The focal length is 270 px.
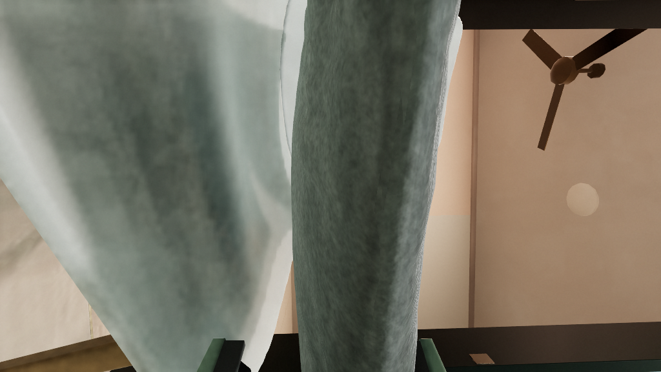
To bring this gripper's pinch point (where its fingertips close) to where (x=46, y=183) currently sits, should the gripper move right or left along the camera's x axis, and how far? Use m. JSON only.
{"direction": "left", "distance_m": 0.101}

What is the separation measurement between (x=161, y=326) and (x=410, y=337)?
156 mm

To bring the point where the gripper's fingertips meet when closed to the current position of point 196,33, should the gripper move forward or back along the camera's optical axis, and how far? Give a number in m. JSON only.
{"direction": "forward", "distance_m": 0.063}

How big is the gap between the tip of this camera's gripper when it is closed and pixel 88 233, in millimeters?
110

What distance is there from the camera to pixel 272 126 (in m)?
0.463

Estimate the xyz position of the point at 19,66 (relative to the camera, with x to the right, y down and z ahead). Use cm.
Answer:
(-10.1, -3.9, 8.9)

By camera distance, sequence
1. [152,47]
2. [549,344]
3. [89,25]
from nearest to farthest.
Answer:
1. [89,25]
2. [152,47]
3. [549,344]

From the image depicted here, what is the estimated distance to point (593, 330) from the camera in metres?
0.780

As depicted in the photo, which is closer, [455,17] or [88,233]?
[455,17]

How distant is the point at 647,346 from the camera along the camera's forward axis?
0.707 meters

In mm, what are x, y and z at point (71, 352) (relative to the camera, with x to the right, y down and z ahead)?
(-246, 159, 261)

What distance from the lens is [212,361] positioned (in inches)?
3.76

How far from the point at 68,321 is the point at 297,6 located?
0.709 m

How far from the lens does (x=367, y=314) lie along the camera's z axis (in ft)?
0.210

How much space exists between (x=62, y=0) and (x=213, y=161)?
116mm

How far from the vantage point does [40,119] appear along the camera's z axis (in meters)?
0.096

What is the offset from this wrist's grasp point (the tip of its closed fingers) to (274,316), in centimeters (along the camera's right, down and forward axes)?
(-7.0, 10.6, 24.7)

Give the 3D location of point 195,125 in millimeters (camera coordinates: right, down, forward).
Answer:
(-86, -38, 175)

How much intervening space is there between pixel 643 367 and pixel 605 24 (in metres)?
0.862

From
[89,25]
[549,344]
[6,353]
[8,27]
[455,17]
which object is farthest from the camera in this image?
[549,344]

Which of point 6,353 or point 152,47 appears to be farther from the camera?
point 6,353

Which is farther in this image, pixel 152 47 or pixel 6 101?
pixel 152 47

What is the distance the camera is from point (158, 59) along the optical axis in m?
0.140

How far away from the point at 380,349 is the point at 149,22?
168 mm

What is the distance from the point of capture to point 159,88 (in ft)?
0.464

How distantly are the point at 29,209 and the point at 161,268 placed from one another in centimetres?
6.9

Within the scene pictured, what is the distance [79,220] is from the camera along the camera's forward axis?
11.3cm
